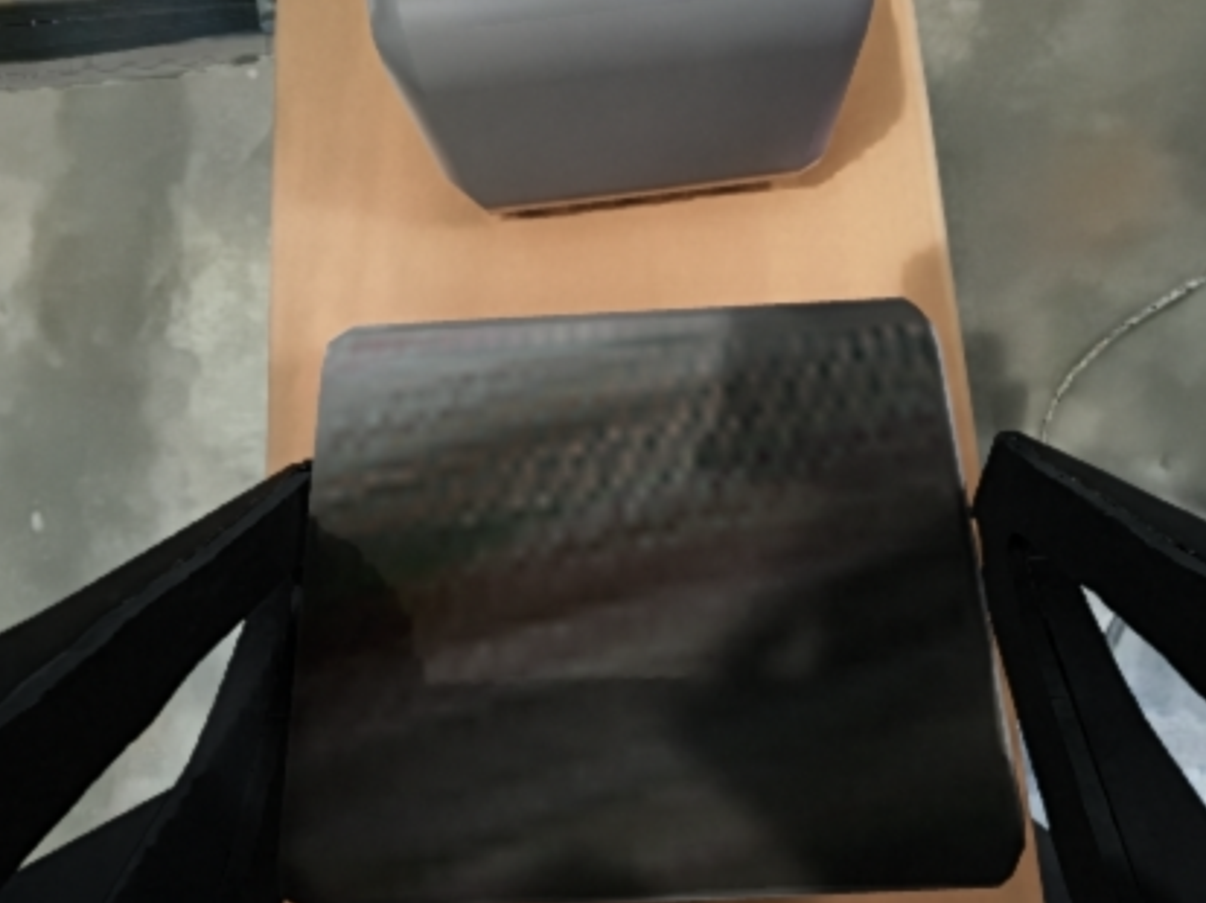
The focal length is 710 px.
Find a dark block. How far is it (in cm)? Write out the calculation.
Position in the image: (578, 703)
Endpoints: (300, 619), (984, 590)
Size in pixels = √((984 − 300)² + (619 − 590)²) = 685 px
Physical size ≈ 7.7 cm
Depth = focal length × physical size / size in pixels = 710 × 7.7 / 685 = 8.0 cm
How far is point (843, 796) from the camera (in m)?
0.074
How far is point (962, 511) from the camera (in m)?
0.084
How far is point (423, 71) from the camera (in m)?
0.097
